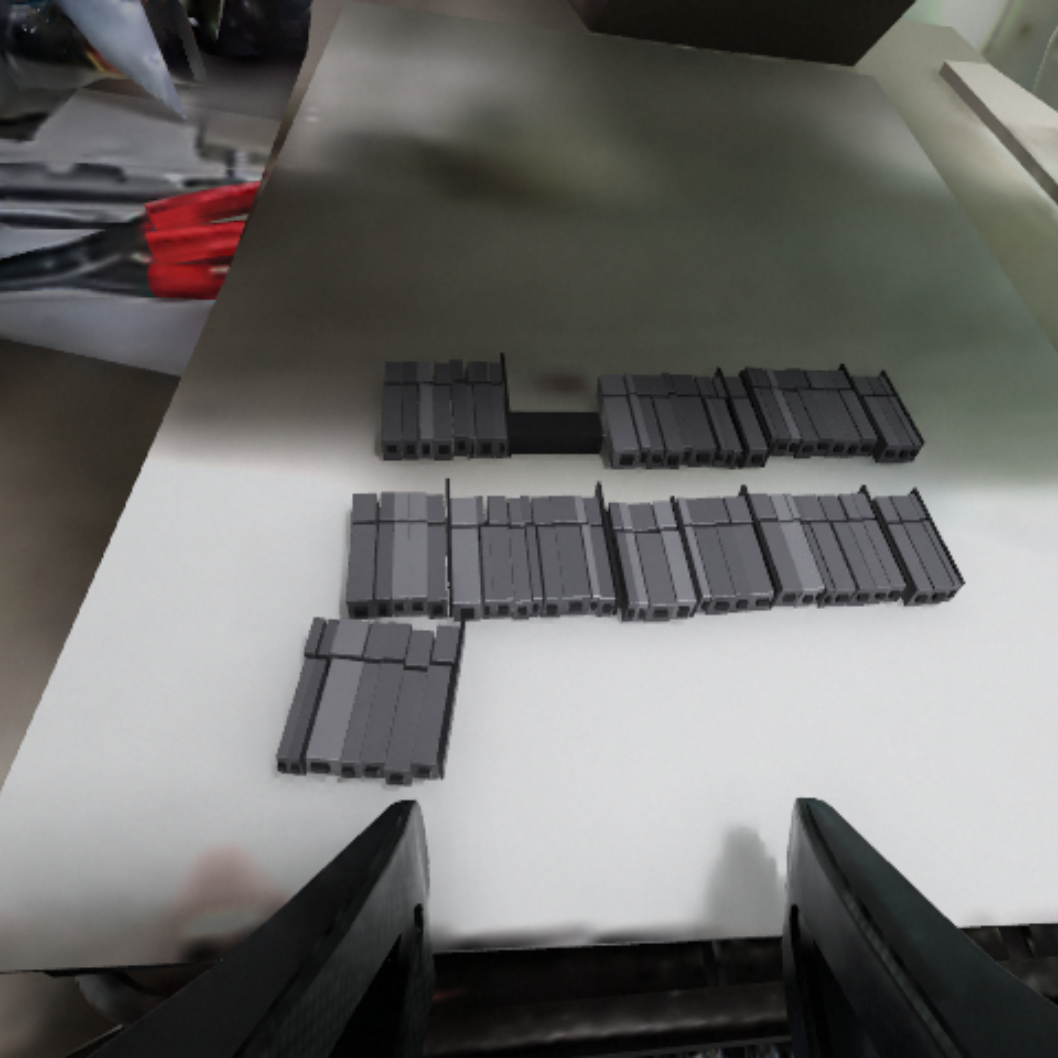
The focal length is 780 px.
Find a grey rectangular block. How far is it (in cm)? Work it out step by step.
Location: (331, 750)
Endpoints: (321, 773), (353, 619)
Apparent size = √((353 - 321)² + (773 - 619)²) = 157 px
Physical size ≈ 2.3 cm
Depth = focal length × physical size / apparent size = 780 × 2.3 / 157 = 11.4 cm
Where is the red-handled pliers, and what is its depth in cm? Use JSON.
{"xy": [5, 281], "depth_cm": 31.4}
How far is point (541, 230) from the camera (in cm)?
21.1
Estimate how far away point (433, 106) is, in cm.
24.8
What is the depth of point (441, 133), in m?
0.24
